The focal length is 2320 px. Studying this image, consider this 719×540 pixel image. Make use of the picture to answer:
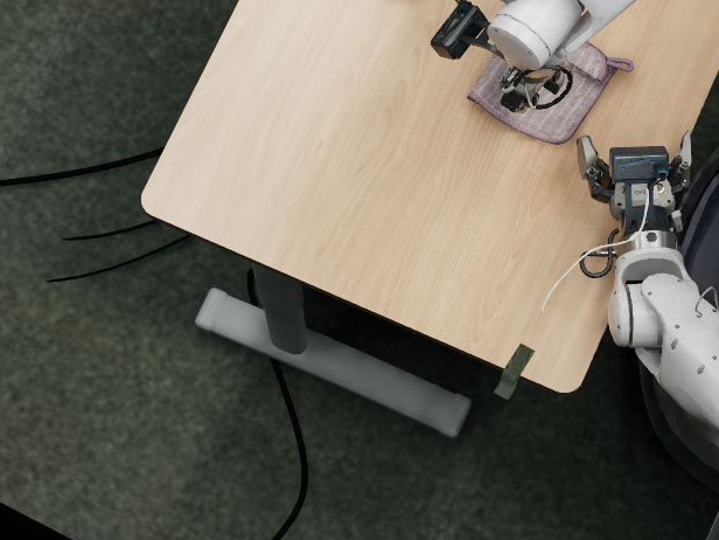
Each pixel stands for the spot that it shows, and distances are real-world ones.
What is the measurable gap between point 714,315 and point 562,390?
0.796 feet

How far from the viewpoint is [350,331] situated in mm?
3509

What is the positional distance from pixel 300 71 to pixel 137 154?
2.315ft

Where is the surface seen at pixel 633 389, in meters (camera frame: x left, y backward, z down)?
(-0.410, -3.478, 0.179)

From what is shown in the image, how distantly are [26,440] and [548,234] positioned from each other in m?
0.983

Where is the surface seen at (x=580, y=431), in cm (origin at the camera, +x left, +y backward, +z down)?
(-33.0, -346.0, 24.1)

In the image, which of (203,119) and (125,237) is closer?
(203,119)

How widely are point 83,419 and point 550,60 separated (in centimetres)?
112.6

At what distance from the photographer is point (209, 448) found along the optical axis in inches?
136.22

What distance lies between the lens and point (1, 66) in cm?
364.2

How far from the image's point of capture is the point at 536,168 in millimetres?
2906

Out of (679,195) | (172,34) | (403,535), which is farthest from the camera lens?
(172,34)

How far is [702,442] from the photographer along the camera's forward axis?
123.41 inches

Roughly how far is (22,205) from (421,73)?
88.2cm

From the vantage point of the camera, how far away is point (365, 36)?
9.712 ft

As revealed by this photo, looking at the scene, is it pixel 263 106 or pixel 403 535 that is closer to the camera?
pixel 263 106

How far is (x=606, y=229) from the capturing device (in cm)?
288.3

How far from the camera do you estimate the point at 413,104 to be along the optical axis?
2.933 metres

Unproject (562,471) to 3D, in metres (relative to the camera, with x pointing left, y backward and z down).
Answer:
(-0.300, -3.443, 0.299)

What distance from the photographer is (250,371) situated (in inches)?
137.54

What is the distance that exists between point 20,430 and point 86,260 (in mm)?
281

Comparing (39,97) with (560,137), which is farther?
(39,97)

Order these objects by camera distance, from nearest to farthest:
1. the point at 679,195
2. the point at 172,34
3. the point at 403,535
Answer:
the point at 679,195, the point at 403,535, the point at 172,34
